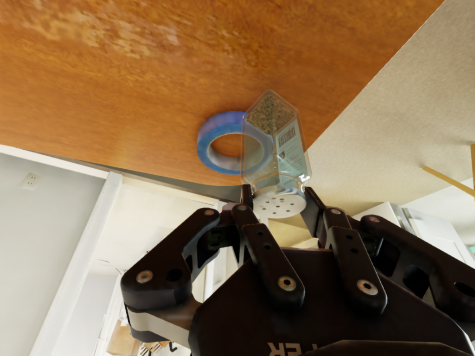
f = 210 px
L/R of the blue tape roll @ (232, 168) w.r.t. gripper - Left
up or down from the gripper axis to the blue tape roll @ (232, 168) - Down
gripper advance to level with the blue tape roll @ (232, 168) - 16.5 cm
